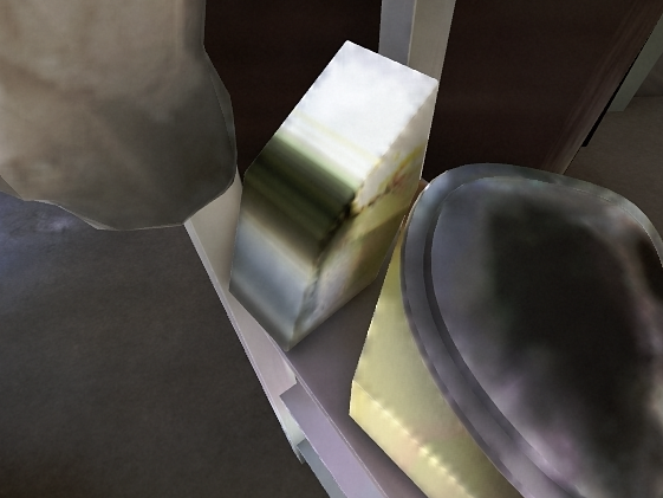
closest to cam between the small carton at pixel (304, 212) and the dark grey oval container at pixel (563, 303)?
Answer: dark grey oval container
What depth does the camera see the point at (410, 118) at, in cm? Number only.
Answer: 16.8
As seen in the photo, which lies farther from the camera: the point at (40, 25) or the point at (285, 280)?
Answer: point at (285, 280)
